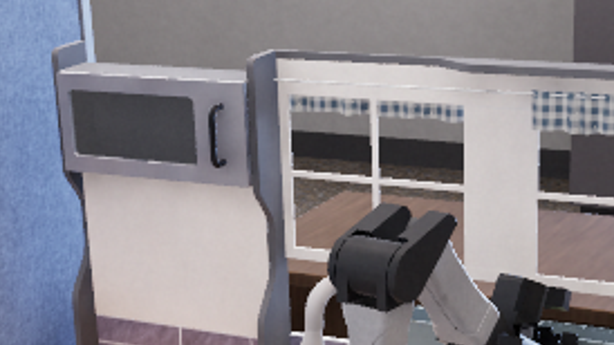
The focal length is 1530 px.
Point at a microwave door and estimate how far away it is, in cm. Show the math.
Location: (200, 115)
Endpoints: (150, 179), (156, 76)
Apparent span = sqrt((156 - 150)^2 + (179 - 76)^2) = 103 px
Actual span ≈ 15.3 cm
Depth = focal length * actual span / apparent span = 1530 * 15.3 / 103 = 227.3 cm
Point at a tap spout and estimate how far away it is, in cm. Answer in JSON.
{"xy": [312, 314], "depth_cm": 207.2}
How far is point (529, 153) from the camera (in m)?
2.029
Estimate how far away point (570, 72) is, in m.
1.931
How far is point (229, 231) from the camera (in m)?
2.274
